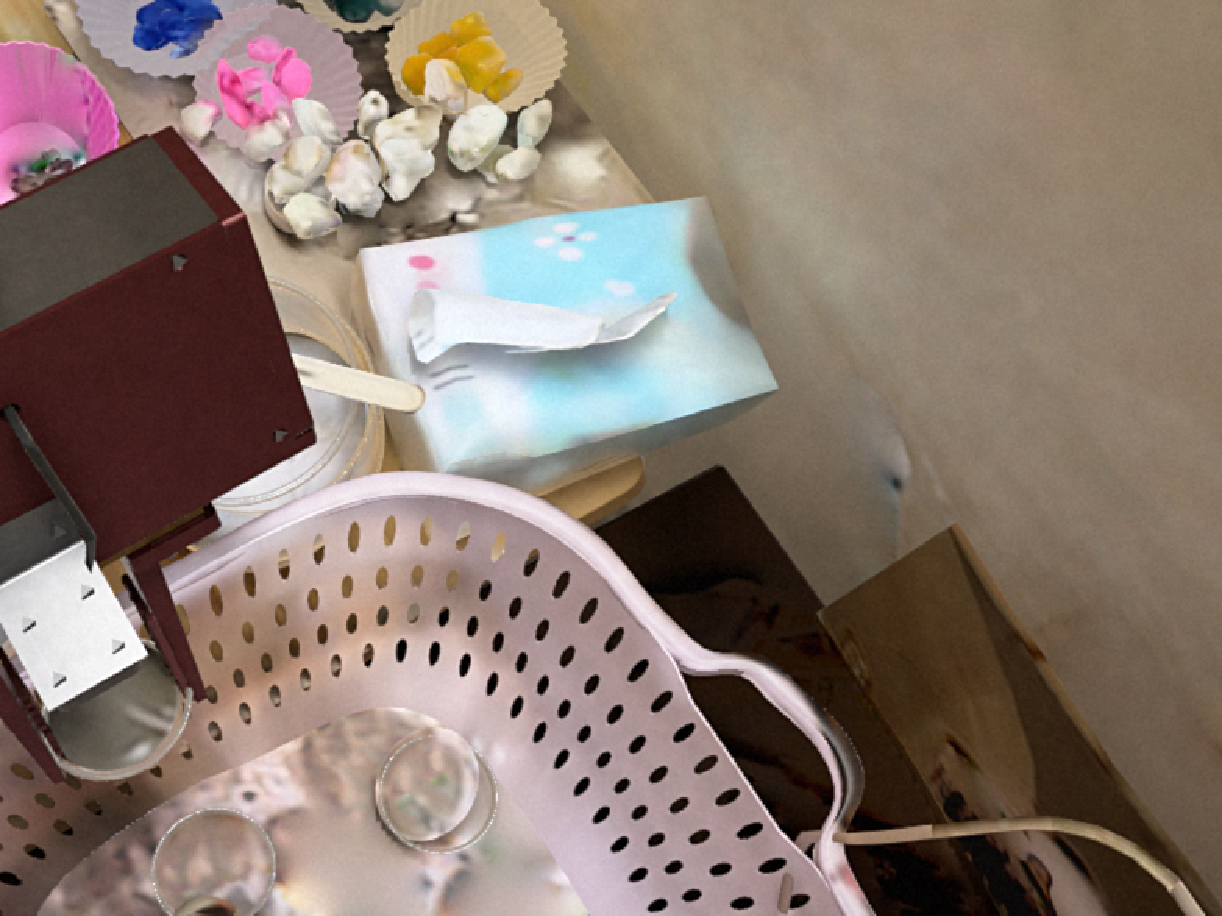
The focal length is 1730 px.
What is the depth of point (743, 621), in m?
0.727
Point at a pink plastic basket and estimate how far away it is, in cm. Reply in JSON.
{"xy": [548, 851], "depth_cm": 65.7}
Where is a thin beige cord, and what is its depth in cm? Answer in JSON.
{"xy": [973, 826], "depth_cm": 51.8}
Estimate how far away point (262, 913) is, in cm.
64.0
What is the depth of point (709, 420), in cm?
68.6
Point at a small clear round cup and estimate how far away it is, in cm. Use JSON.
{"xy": [241, 860], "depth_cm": 63.6}
